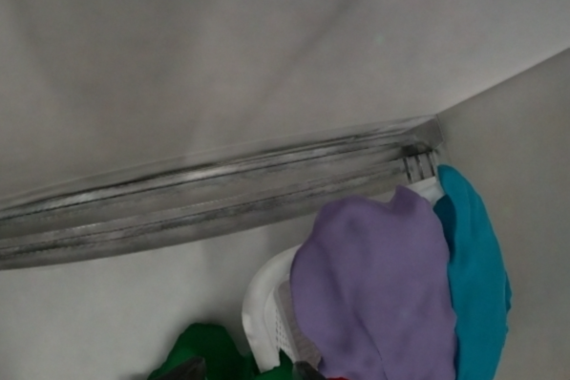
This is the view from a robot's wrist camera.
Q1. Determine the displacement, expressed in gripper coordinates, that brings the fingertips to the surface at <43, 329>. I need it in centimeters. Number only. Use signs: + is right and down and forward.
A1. (-22.5, 10.3, 4.7)

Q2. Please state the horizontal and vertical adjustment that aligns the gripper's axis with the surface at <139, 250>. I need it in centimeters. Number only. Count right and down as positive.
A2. (-11.6, 3.9)

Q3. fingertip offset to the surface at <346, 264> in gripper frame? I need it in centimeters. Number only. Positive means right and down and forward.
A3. (5.7, -0.7, 5.8)

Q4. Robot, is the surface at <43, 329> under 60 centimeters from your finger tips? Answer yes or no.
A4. yes

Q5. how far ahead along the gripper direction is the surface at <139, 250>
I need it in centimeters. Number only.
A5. 13.2

